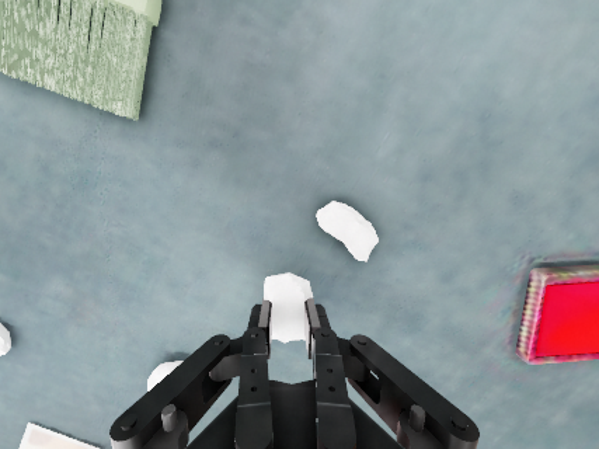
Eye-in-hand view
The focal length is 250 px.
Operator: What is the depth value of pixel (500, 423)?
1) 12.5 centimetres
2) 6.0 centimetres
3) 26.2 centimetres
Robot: 3
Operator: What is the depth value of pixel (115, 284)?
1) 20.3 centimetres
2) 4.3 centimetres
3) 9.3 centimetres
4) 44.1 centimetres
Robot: 1
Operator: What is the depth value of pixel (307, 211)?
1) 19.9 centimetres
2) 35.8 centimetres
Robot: 1
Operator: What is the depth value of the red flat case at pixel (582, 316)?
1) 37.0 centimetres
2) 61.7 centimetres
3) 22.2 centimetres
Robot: 3
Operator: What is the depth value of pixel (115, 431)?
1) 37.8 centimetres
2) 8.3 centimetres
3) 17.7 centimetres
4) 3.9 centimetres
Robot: 2
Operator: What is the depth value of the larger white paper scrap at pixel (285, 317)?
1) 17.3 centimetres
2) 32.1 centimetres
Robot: 1
